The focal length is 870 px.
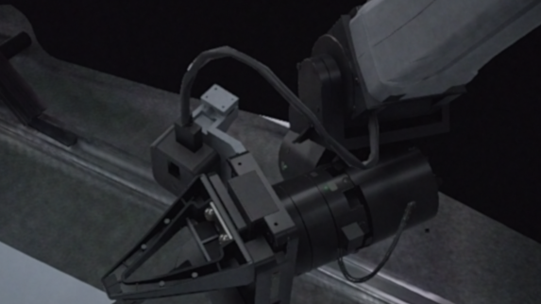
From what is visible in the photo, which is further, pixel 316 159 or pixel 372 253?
pixel 372 253

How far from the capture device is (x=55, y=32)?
1.523m

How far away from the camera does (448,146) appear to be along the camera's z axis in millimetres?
1268

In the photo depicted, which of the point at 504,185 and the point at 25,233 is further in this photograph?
the point at 25,233

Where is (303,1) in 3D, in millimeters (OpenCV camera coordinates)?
(48, -218, 1260)

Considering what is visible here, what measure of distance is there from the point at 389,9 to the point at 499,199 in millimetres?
882

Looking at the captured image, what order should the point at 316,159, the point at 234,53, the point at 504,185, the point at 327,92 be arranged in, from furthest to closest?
the point at 504,185, the point at 316,159, the point at 327,92, the point at 234,53

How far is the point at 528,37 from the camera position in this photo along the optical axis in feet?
3.679

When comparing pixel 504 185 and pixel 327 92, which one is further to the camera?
pixel 504 185

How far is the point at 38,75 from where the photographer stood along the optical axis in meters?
1.819

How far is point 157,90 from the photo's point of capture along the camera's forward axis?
182.7 cm

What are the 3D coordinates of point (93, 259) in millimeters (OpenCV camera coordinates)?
(-296, 179, 1458)

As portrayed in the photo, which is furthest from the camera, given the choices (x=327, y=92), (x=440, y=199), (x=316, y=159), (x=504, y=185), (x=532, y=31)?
(x=440, y=199)

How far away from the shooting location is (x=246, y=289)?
20.06 inches

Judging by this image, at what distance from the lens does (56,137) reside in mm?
1611

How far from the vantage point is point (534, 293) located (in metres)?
1.519

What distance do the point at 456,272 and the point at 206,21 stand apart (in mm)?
621

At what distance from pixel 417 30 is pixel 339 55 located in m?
0.070

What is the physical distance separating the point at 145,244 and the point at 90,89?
135.3 cm

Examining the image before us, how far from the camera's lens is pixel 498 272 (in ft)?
5.071

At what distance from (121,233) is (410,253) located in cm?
51.0

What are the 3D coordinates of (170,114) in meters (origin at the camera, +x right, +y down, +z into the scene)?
(-0.204, -0.076, 1.771)

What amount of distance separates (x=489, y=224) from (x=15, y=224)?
33.83 inches
